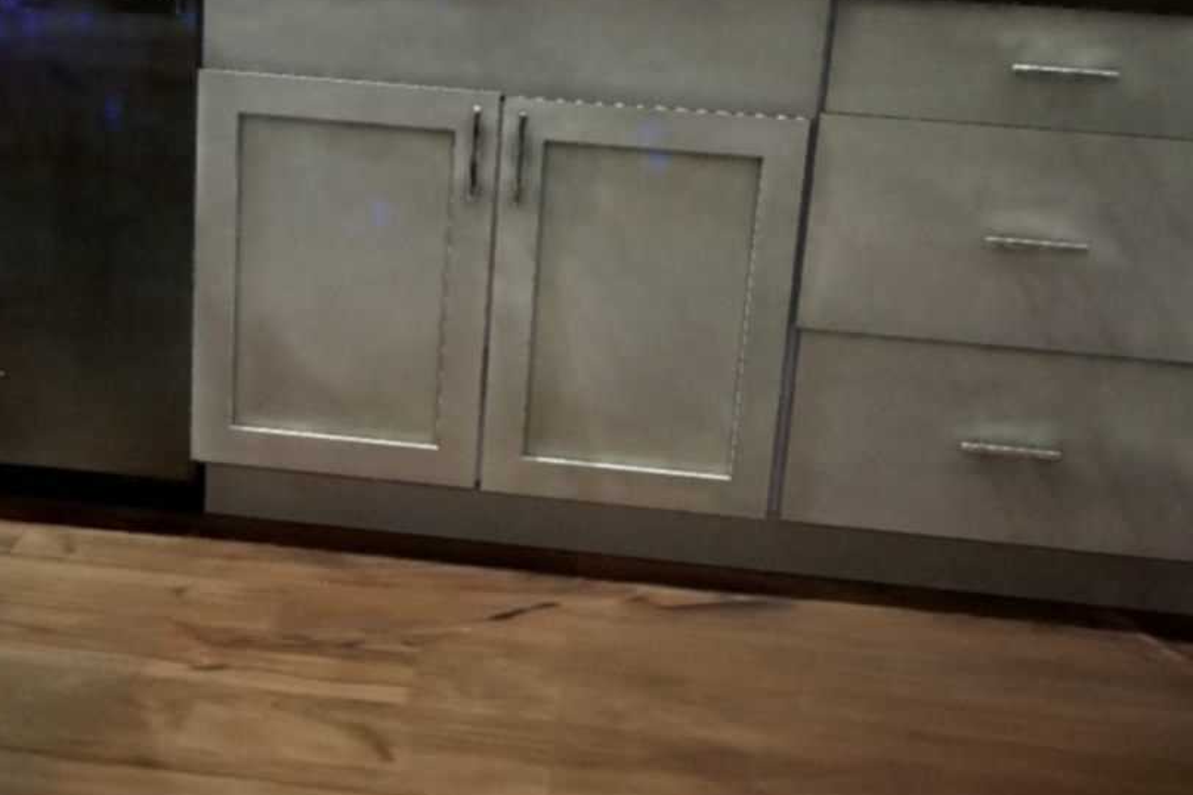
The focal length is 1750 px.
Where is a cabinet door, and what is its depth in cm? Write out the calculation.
Pixel: (342, 302)
Edges: (323, 472), (349, 81)
Size in the image = sqrt((349 - 323)^2 + (472 - 81)^2) = 392 px
Real size ≈ 57.8 cm
Distance = focal length * real size / size in the image = 1750 * 57.8 / 392 = 258.0 cm
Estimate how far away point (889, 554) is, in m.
2.572
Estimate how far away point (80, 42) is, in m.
2.432
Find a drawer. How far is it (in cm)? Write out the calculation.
Pixel: (1011, 482)
Edges: (985, 540), (1005, 346)
Size in the image = sqrt((1005 - 985)^2 + (540 - 346)^2) = 195 px
Real size ≈ 28.6 cm
Distance = focal length * real size / size in the image = 1750 * 28.6 / 195 = 256.7 cm
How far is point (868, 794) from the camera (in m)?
2.034
